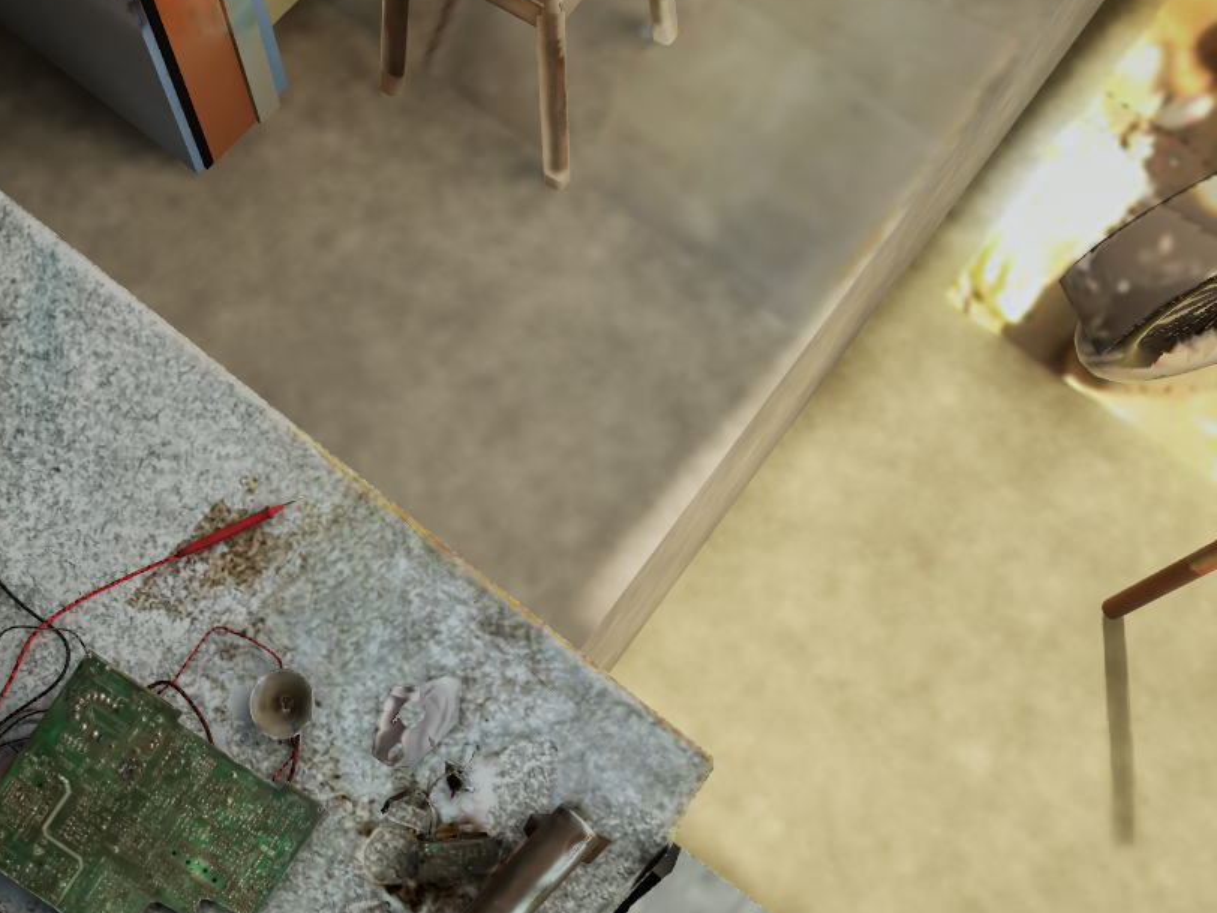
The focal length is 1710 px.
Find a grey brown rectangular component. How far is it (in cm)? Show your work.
Position in the image: (451, 856)
Opposite edges: (418, 852), (501, 844)
Span in the image = √((501 − 418)² + (852 − 844)²) = 83 px
Real span ≈ 7.0 cm
Depth = focal length × real span ÷ span in the image = 1710 × 7.0 ÷ 83 = 144.2 cm
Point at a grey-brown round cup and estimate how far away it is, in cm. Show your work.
Position in the image: (276, 696)
Opposite edges: (282, 669), (282, 738)
Span in the image = 738 − 669 = 69 px
Real span ≈ 5.8 cm
Depth = focal length × real span ÷ span in the image = 1710 × 5.8 ÷ 69 = 143.7 cm
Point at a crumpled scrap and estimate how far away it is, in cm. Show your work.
Position in the image: (433, 729)
Opposite edges: (402, 772), (428, 680)
Span in the image = √((428 − 402)² + (772 − 680)²) = 96 px
Real span ≈ 8.0 cm
Depth = focal length × real span ÷ span in the image = 1710 × 8.0 ÷ 96 = 142.5 cm
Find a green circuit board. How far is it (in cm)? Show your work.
Position in the image: (62, 846)
Opposite edges: (22, 746), (263, 906)
Span in the image = √((263 − 22)² + (906 − 746)²) = 289 px
Real span ≈ 23.9 cm
Depth = focal length × real span ÷ span in the image = 1710 × 23.9 ÷ 289 = 141.4 cm
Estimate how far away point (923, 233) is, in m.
2.821
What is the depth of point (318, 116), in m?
2.591
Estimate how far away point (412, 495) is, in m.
2.351
